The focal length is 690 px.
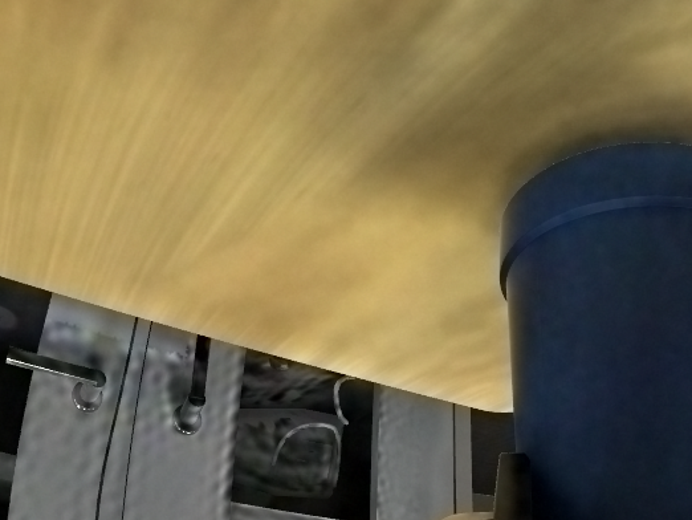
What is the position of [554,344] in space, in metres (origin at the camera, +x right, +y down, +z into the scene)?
(0.046, 0.019, 0.147)

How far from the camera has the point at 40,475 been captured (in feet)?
2.053

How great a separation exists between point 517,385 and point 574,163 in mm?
56

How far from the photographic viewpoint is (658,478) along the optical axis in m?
0.119

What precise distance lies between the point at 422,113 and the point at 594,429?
91 millimetres

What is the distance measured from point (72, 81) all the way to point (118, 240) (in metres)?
0.076

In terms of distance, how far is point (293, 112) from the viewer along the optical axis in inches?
7.08

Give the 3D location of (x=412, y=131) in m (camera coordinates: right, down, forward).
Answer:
(0.017, -0.034, 0.182)

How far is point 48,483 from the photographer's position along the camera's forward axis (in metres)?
0.626

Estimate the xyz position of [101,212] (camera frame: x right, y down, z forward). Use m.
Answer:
(-0.082, -0.017, 0.224)

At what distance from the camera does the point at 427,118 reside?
17.8 cm

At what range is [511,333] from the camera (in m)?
0.172

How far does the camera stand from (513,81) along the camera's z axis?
0.534 feet

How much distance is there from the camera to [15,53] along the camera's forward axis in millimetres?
165

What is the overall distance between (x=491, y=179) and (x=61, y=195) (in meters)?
0.137

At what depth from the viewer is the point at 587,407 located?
0.134 meters
